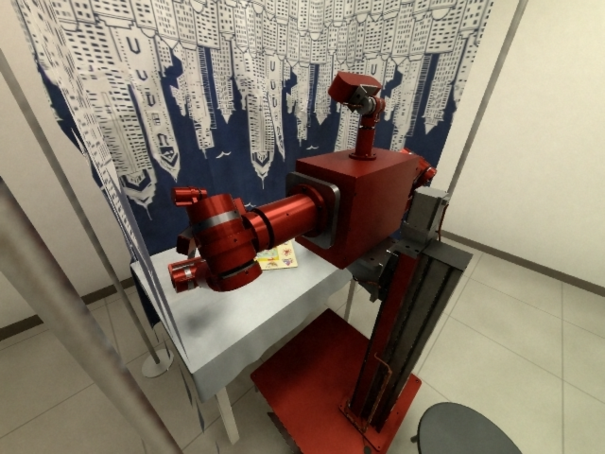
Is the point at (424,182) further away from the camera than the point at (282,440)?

nope

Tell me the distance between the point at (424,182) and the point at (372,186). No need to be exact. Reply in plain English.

About 0.44 m.

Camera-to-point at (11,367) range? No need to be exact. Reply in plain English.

Somewhere near 1.25 m.

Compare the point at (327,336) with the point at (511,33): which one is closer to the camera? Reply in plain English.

The point at (511,33) is closer.

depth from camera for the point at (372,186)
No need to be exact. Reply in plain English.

Its depth is about 0.47 m.

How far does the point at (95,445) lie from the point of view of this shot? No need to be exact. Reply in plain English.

Estimated at 0.99 m.

